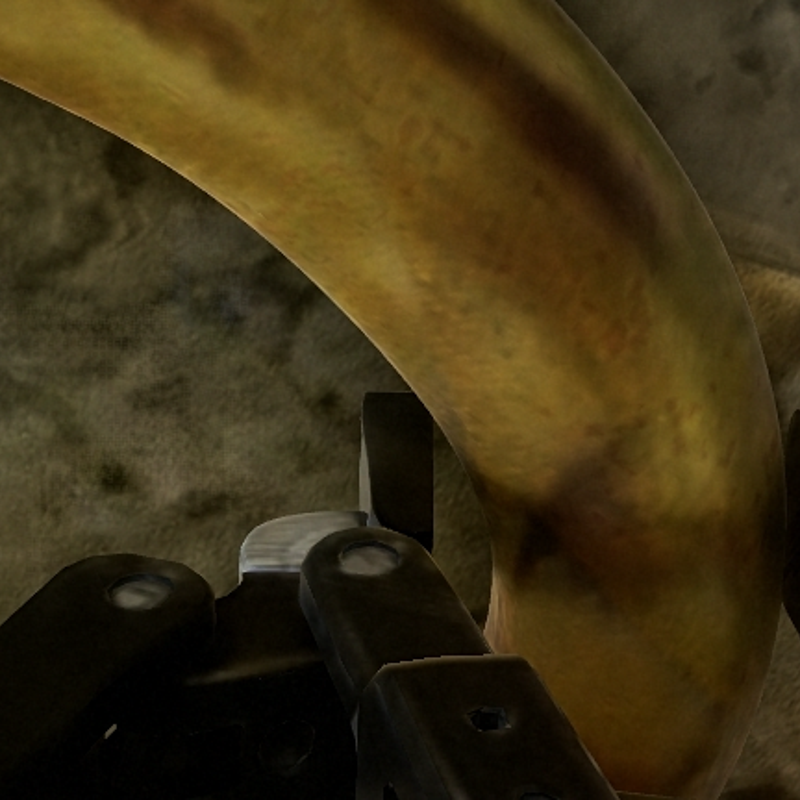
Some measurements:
### hand lined up w/ point column 778, row 154 to within 3 cm? Write 1 for yes and 0 for no.
0

